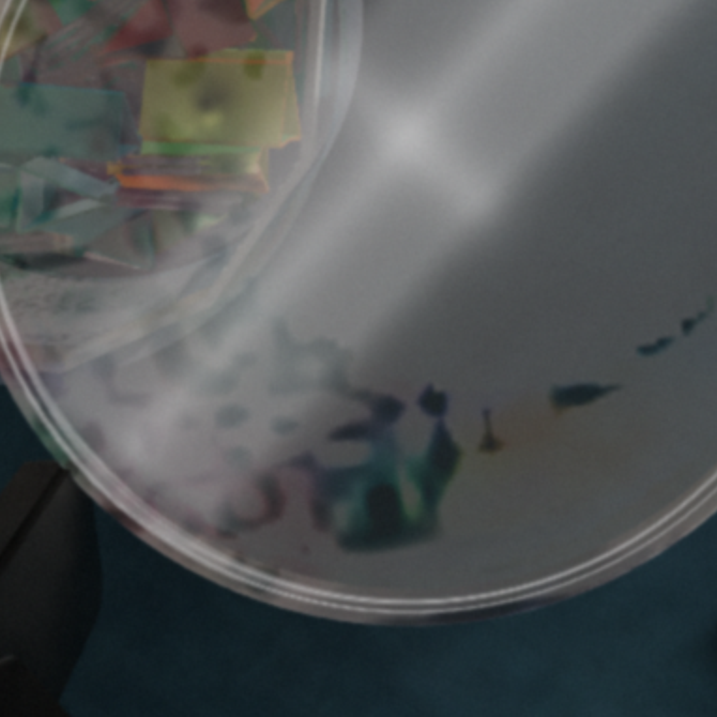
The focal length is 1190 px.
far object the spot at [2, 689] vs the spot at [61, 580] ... spot at [61, 580]
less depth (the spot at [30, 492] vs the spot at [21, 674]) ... spot at [21, 674]
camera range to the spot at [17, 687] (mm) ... 89
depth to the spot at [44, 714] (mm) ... 86
